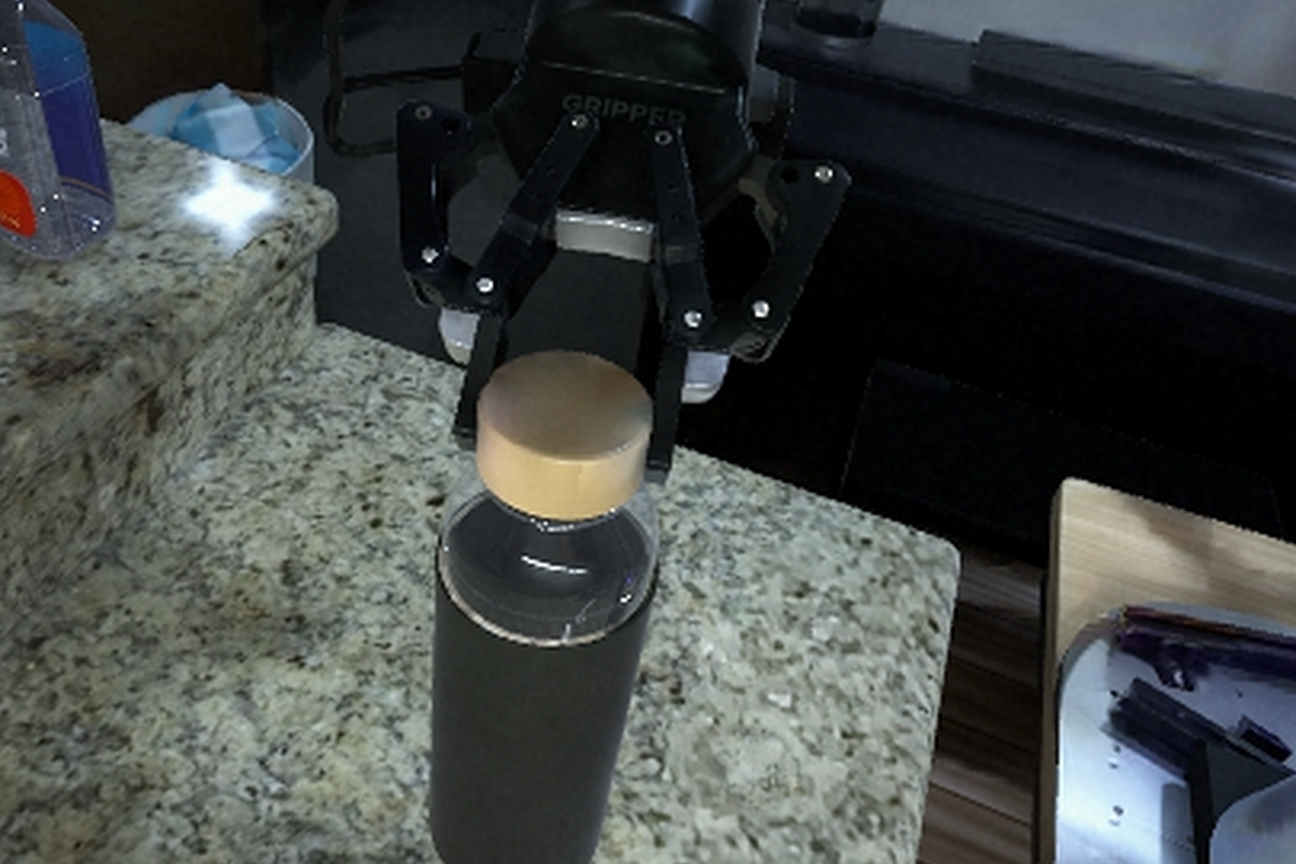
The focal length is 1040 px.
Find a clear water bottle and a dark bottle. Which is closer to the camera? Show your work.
Clear water bottle: pixel (40, 104), depth ≈ 56.5 cm
Dark bottle: pixel (561, 699), depth ≈ 32.3 cm
Comparison: 32.3 < 56.5
Answer: dark bottle
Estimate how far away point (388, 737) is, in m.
0.538
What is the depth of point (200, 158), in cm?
74.1
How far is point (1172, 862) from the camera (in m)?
0.579
